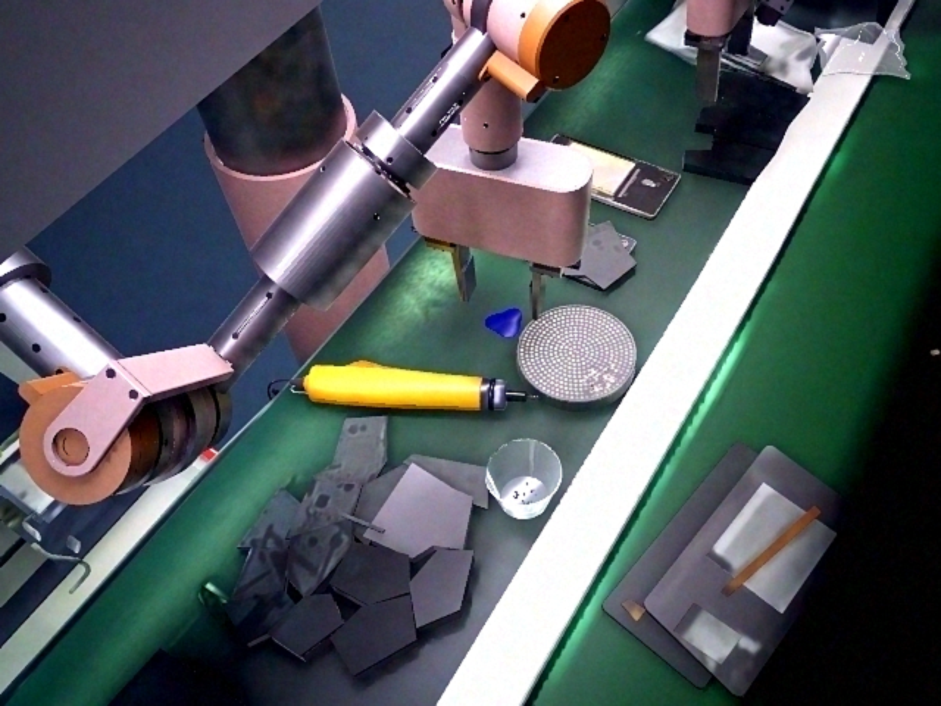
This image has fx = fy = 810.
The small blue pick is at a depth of eighty-three centimetres.
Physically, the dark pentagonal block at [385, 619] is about six centimetres in length.
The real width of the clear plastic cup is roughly seven centimetres.
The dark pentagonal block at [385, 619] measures five centimetres across.
